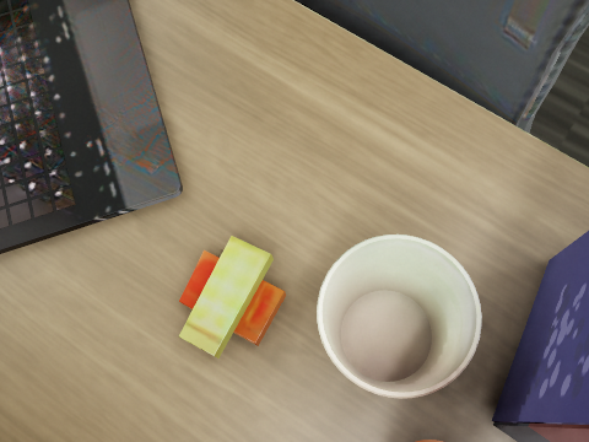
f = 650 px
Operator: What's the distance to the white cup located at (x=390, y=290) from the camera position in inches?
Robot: 19.0 inches
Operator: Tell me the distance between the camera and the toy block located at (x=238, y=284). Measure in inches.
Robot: 18.2 inches
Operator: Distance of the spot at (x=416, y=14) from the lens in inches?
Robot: 21.2 inches
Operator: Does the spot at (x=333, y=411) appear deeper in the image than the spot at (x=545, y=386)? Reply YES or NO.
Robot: YES
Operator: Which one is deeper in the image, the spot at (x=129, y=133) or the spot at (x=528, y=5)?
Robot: The spot at (x=129, y=133)
